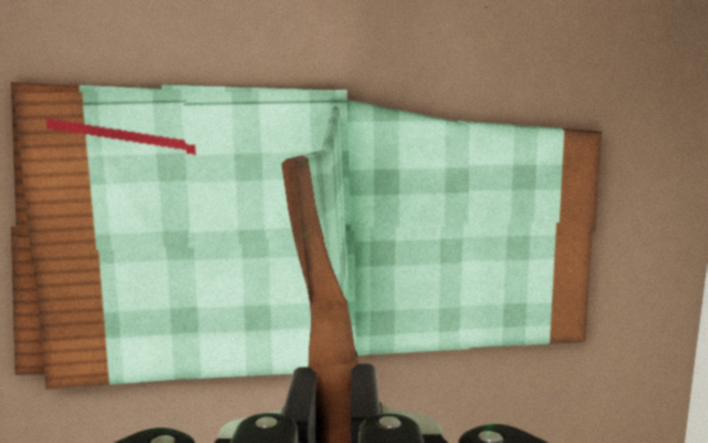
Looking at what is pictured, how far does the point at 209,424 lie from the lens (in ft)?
1.166

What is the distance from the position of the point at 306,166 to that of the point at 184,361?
18.8 cm

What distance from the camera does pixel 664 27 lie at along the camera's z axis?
0.364 metres

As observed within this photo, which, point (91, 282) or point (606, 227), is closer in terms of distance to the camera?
point (91, 282)

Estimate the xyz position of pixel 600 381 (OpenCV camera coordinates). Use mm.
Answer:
(152, 98, 390)

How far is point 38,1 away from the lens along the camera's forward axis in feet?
1.025

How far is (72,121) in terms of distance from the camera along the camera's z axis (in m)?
0.314

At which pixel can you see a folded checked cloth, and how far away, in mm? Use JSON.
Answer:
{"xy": [190, 287], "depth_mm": 334}

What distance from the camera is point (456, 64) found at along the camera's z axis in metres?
0.349

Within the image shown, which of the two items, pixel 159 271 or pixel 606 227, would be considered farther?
pixel 606 227

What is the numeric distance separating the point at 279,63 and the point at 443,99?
0.300ft

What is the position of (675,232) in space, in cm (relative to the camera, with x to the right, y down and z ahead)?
(19.5, 0.6, 38.3)

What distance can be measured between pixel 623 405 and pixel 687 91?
7.67 inches

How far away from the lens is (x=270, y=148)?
33.0 cm

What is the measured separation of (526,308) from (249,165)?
17.9 centimetres

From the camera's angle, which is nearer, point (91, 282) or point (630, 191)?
point (91, 282)

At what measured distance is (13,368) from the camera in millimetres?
335

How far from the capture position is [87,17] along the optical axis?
0.317 m
